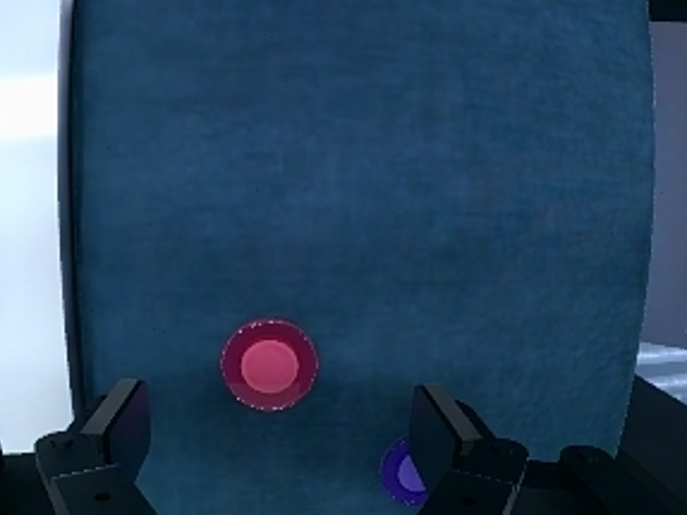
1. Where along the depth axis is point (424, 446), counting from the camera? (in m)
0.135 m
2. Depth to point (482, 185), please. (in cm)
17.7 cm
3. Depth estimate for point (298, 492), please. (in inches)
7.2 in
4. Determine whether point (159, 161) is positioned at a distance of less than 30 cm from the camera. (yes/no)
yes
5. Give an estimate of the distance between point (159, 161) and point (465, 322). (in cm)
11.3 cm
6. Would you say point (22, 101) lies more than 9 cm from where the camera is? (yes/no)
yes
